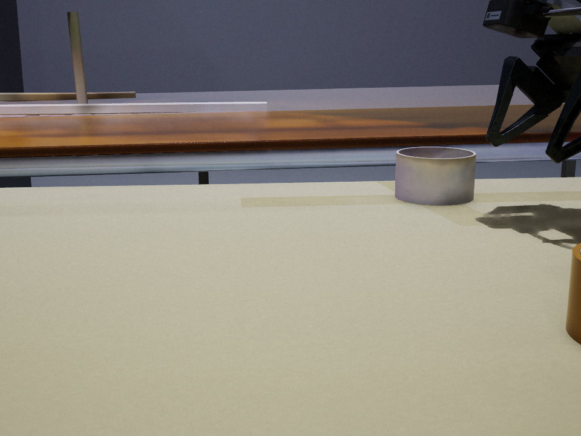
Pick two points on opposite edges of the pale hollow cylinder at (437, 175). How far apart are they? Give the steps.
Real size ≈ 8.1 cm
Edges: (395, 174), (475, 177)
Apparent size = √((475 - 395)² + (177 - 174)²) = 80 px
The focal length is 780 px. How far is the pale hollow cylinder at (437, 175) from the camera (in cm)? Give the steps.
Distance = focal length × real size / apparent size = 780 × 8.1 / 80 = 79.0 cm
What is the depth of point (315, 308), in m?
0.504
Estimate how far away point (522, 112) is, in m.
1.639
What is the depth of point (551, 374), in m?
0.405
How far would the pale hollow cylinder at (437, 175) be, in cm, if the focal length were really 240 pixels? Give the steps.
Distance = focal length × real size / apparent size = 240 × 8.1 / 80 = 24.3 cm
